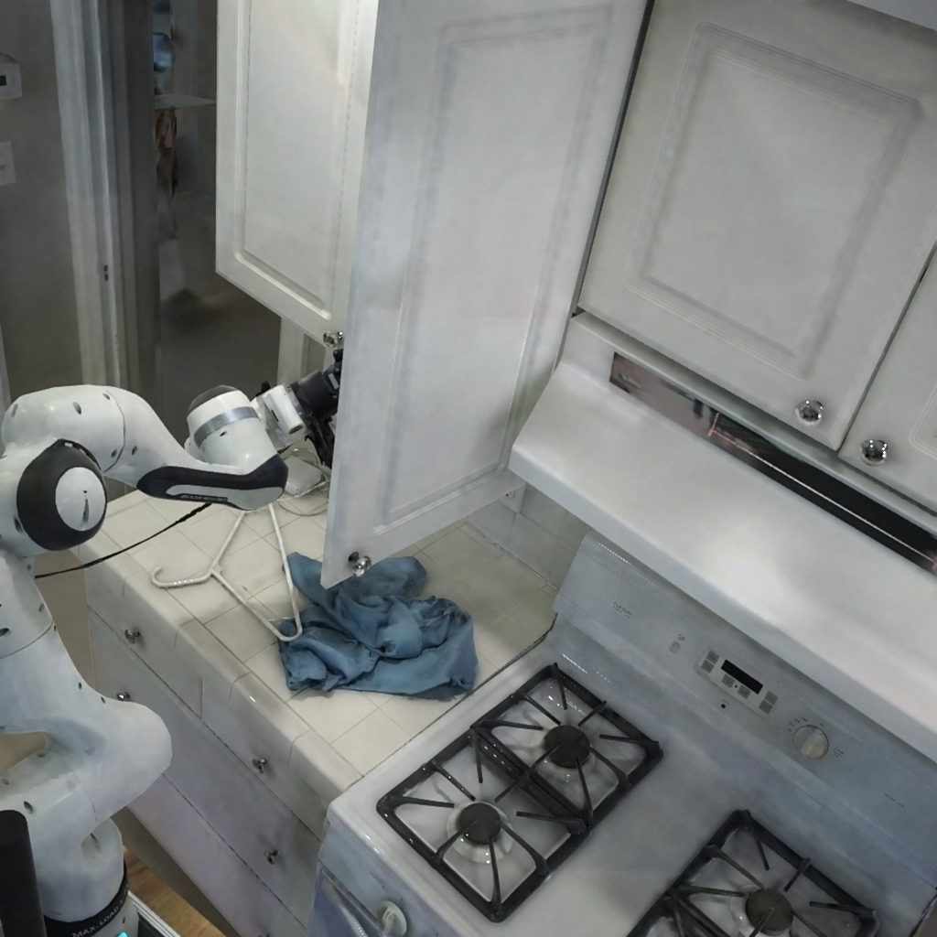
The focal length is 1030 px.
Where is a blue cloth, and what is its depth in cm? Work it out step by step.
Pixel: (408, 670)
Opposite edges: (300, 620), (473, 631)
Size in pixels = sqrt((473 - 300)**2 + (631 - 620)**2) = 173 px
Real size ~ 30.9 cm
Depth = focal length * real size / size in pixels = 1030 * 30.9 / 173 = 184.0 cm
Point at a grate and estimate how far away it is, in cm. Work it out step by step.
Pixel: (597, 705)
Opposite edges: (512, 692), (631, 791)
Size in pixels = sqrt((631 - 512)**2 + (791 - 692)**2) = 155 px
Real size ~ 26.0 cm
Depth = focal length * real size / size in pixels = 1030 * 26.0 / 155 = 172.8 cm
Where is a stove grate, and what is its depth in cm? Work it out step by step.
Pixel: (494, 914)
Opposite edges: (424, 763), (545, 881)
Size in pixels = sqrt((545 - 424)**2 + (881 - 763)**2) = 169 px
Real size ~ 26.2 cm
Depth = focal length * real size / size in pixels = 1030 * 26.2 / 169 = 159.7 cm
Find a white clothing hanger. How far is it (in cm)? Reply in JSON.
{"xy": [216, 573], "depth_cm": 190.5}
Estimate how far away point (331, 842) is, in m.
1.599
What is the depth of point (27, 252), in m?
2.727
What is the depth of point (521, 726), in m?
1.739
